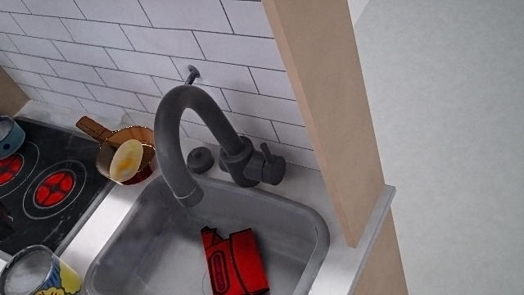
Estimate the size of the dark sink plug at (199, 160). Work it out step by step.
Real size ≈ 3.1 cm
Edges: (189, 166), (212, 153)
Size in pixels = √((212 - 189)² + (166 - 153)²) = 26 px
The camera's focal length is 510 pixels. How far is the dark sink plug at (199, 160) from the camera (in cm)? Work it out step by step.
Depth = focal length × real size / size in pixels = 510 × 3.1 / 26 = 60.8 cm
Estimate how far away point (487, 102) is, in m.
1.41
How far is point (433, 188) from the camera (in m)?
1.28
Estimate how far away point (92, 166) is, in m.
0.67
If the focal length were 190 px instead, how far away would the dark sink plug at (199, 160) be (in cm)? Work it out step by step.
Depth = focal length × real size / size in pixels = 190 × 3.1 / 26 = 22.7 cm
